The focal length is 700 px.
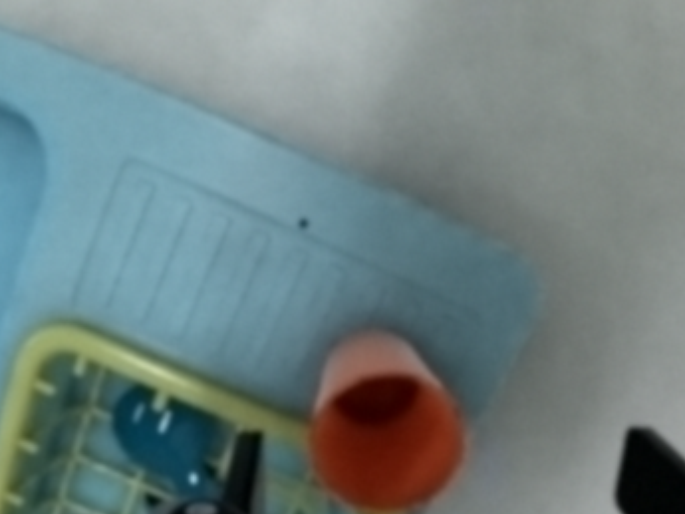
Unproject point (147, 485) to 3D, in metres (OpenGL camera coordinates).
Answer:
(-0.084, -0.096, -0.281)

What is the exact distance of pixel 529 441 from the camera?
329 mm

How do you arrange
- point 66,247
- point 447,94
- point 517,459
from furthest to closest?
point 517,459 > point 447,94 > point 66,247

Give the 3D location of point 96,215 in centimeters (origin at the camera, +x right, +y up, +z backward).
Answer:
(-8.0, 1.5, -21.9)

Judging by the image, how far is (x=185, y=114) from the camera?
21.5cm

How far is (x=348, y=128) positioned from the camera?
0.302 metres

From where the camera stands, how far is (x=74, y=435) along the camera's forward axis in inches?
11.10

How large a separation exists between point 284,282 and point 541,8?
17.6 cm

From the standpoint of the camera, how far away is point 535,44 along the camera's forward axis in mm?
298

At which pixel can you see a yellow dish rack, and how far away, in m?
(167, 380), 0.222 m

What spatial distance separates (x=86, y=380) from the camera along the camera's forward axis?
0.278 m

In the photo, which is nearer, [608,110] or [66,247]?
[66,247]

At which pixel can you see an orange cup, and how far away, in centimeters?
(404, 463), 19.9 centimeters

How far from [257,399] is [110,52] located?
0.171m

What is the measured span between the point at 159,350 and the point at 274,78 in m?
0.133

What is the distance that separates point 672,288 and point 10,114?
12.14 inches

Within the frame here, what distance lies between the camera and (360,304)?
0.744 ft

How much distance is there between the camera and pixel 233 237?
0.731 ft
